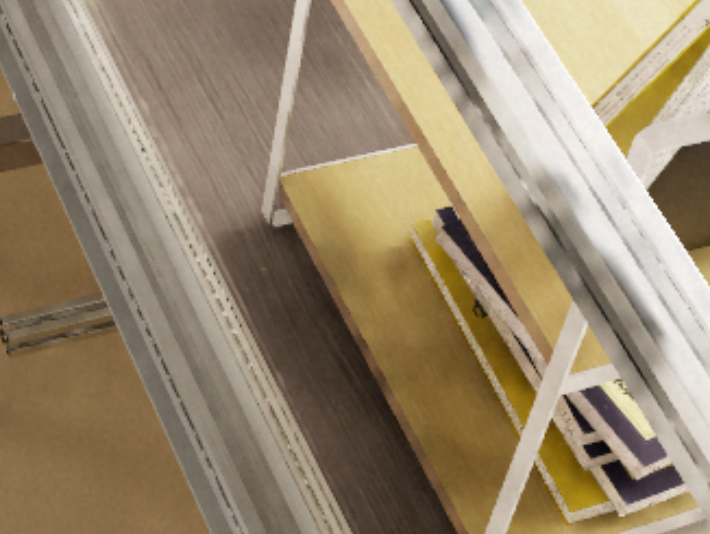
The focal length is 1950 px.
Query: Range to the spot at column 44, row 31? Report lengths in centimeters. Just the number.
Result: 137.1
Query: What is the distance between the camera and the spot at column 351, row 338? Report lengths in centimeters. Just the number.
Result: 112.5
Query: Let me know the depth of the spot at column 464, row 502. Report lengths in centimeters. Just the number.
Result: 101.2
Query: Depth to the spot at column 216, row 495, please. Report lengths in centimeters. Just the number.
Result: 115.8
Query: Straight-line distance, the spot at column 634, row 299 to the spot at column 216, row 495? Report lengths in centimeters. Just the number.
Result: 58.2
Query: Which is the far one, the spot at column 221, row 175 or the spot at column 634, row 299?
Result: spot at column 221, row 175
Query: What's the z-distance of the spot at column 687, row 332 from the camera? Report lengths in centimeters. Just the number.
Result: 62.2
